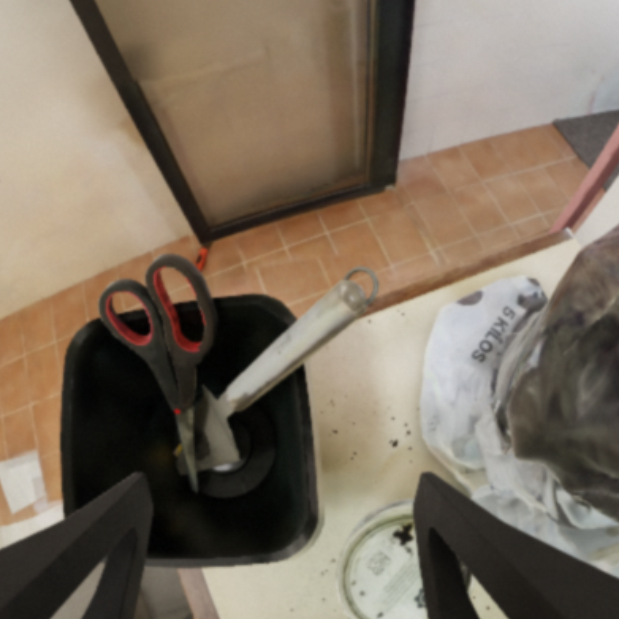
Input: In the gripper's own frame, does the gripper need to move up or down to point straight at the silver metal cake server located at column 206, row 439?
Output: Move the gripper down.
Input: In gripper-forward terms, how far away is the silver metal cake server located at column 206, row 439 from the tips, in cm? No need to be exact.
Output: 20 cm from the fingertips.
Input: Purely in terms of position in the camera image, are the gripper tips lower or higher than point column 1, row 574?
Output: The gripper tips are higher in the camera image.
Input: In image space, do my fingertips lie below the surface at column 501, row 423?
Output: Yes.
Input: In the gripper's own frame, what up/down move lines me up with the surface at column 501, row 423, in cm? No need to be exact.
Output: Shift 10 cm down.
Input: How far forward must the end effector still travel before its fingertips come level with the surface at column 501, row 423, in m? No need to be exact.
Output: Still 0.17 m.
